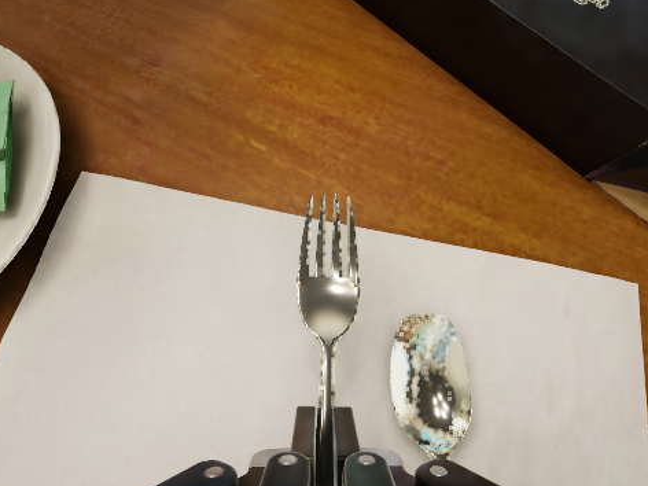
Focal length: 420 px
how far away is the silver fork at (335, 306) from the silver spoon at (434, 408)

around 9.3 centimeters

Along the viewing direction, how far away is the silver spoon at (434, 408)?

around 22.7 centimeters

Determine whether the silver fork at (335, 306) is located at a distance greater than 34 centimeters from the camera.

nope

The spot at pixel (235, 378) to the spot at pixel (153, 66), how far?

around 22.8 centimeters

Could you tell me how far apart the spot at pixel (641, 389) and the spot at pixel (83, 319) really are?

around 31.1 centimeters

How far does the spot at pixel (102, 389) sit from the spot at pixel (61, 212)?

around 11.1 centimeters

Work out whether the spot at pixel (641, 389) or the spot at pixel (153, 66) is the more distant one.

the spot at pixel (153, 66)

